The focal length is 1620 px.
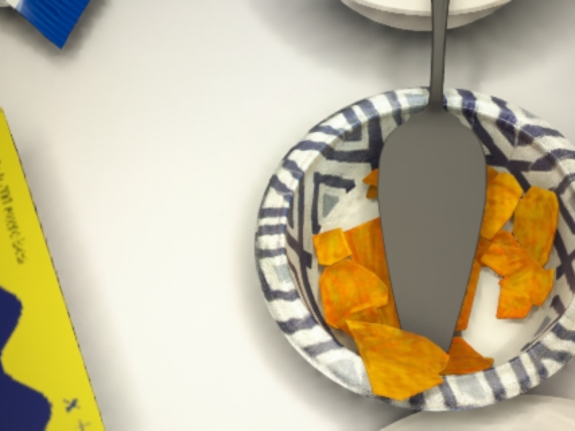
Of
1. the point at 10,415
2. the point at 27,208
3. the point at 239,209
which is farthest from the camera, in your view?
the point at 239,209

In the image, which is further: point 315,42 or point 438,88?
point 315,42

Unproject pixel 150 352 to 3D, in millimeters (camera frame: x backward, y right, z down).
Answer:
(-700, -59, 59)

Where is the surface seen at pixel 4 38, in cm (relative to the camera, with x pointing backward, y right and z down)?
(-78.2, -13.6, -8.5)

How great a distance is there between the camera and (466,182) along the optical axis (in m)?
0.70

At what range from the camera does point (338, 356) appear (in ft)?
2.15

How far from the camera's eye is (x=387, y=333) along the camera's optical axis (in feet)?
2.20

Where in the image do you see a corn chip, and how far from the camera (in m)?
[420,365], 0.653 m

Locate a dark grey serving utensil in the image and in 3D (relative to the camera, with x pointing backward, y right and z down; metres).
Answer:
(447, 175), at (-0.702, 0.069, -0.017)

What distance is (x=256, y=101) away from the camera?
29.94 inches

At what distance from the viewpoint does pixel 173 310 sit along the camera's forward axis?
27.92 inches

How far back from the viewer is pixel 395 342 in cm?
66.4

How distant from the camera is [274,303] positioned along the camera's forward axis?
671 mm

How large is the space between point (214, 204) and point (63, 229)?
2.71 inches

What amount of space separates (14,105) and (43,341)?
154mm

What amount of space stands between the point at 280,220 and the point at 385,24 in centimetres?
14.1

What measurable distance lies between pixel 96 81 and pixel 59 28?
3.0 cm

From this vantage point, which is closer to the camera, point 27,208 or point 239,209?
point 27,208

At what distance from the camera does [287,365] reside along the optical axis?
2.281 ft
